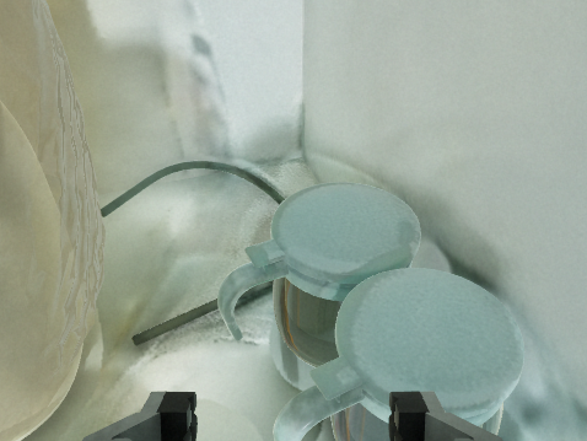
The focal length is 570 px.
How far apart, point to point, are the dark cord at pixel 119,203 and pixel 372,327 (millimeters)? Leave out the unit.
260
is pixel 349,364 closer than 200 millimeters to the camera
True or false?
False
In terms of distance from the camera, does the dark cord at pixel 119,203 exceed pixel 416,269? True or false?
True
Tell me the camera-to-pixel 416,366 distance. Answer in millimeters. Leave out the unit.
246
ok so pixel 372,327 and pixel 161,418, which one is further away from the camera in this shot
pixel 372,327
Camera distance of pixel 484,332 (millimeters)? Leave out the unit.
261
